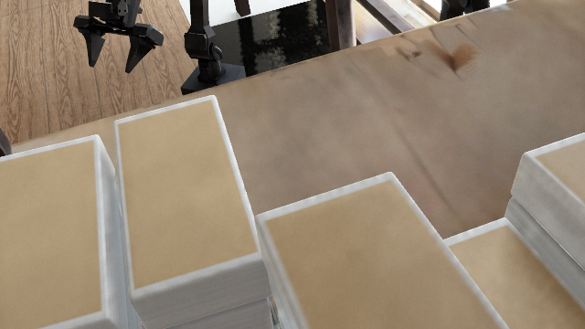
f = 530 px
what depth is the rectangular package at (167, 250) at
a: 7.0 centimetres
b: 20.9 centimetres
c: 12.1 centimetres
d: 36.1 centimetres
d
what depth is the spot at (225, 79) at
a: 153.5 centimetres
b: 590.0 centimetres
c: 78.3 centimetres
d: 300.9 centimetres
a
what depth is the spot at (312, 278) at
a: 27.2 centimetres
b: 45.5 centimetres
a
